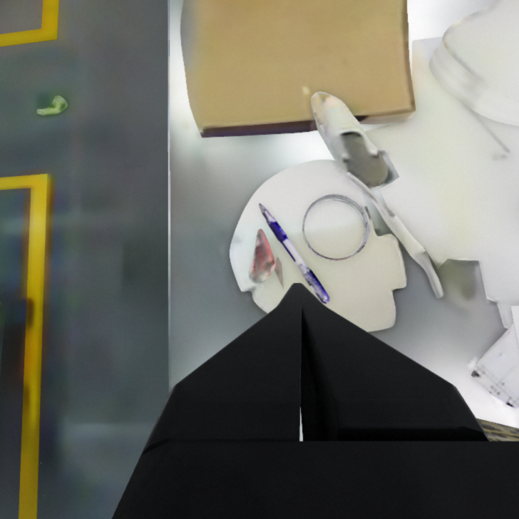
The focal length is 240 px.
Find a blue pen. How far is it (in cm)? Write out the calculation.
Pixel: (283, 241)
Edges: (258, 203), (327, 302)
Size in the image = sqrt((327 - 258)^2 + (302 - 203)^2) = 121 px
Real size ≈ 15.1 cm
Distance from the camera = focal length * real size / size in the image = 240 * 15.1 / 121 = 30.0 cm
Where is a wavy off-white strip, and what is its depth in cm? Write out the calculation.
Pixel: (384, 211)
Edges: (360, 181), (442, 289)
Size in the image = sqrt((442 - 360)^2 + (289 - 181)^2) = 136 px
Real size ≈ 16.7 cm
Distance from the camera = focal length * real size / size in the image = 240 * 16.7 / 136 = 29.5 cm
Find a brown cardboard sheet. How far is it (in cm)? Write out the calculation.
Pixel: (345, 33)
Edges: (181, 43), (408, 24)
Size in the image = sqrt((408 - 181)^2 + (43 - 24)^2) = 228 px
Real size ≈ 31.9 cm
Distance from the camera = focal length * real size / size in the image = 240 * 31.9 / 228 = 33.6 cm
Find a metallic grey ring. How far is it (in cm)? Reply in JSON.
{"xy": [318, 202], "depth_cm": 30.1}
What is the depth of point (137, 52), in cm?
124.2
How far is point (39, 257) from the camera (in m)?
1.148
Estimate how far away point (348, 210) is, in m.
0.314
